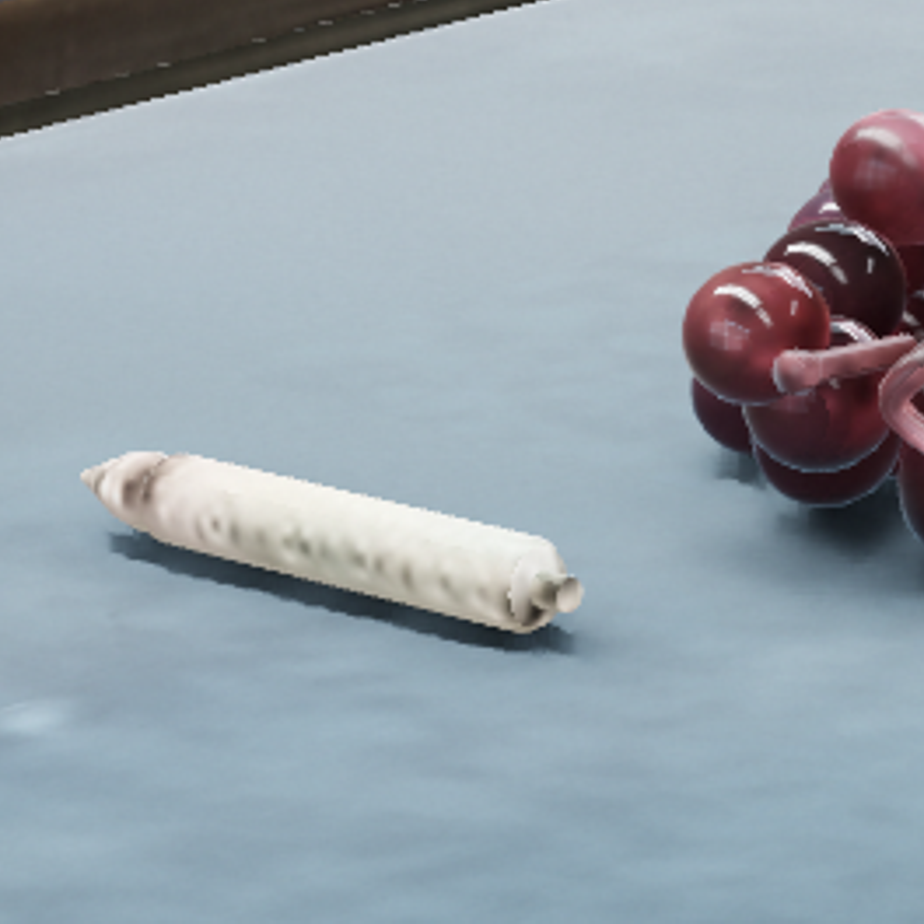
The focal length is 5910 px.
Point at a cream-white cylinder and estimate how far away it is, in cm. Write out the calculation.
Pixel: (201, 505)
Edges: (320, 580), (342, 490)
Apparent size = √((342 − 320)² + (580 − 490)²) = 93 px
Physical size ≈ 1.2 cm
Depth = focal length × physical size / apparent size = 5910 × 1.2 / 93 = 76.3 cm
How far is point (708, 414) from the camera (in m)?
0.83
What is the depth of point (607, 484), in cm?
83.4
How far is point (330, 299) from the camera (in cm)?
94.3
